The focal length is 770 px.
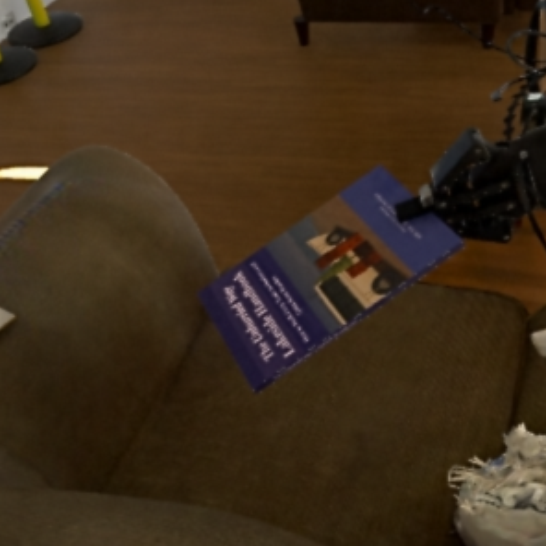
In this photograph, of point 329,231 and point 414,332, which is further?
point 414,332

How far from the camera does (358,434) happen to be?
1.09 metres

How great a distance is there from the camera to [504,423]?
1.09 meters

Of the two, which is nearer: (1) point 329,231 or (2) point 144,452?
(1) point 329,231

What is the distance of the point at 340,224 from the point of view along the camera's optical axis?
2.510ft

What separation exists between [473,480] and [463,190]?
0.857ft

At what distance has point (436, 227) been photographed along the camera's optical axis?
0.70m

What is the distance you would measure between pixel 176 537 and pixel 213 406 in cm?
54.0

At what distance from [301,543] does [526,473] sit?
0.702 feet

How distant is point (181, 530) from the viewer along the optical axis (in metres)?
0.64

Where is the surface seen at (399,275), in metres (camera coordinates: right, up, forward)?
(0.113, -0.003, 0.687)

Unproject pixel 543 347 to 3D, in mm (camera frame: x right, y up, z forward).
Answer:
(280, -77, 781)

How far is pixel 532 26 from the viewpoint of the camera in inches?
58.78

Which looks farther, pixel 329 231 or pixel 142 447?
pixel 142 447

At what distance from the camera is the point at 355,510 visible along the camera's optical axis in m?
1.00

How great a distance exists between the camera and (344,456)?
1070mm

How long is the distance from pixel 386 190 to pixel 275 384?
1.613 feet
